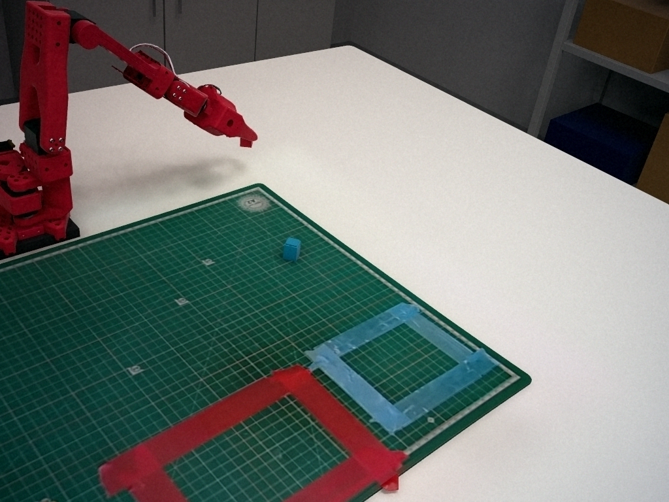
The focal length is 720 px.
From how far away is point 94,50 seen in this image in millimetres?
2409

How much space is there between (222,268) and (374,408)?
0.823 feet

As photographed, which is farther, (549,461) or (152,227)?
(152,227)

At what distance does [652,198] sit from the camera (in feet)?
3.512

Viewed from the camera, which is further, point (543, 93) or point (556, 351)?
point (543, 93)

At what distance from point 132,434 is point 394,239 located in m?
0.420

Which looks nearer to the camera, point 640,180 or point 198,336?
point 198,336

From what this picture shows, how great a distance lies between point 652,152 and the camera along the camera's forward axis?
233.2 cm

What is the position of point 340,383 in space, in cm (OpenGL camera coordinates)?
(0.5, -12.5, -67.5)

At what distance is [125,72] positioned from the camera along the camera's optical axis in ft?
2.693

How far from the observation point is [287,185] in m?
0.975

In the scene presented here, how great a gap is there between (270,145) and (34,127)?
39.0 centimetres

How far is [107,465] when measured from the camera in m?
0.571

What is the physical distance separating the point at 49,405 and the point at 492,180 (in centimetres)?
69.3

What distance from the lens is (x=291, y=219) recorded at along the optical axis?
0.900 metres

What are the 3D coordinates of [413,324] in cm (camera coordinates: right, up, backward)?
(8.3, -7.8, -75.9)

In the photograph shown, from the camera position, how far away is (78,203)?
2.887 ft
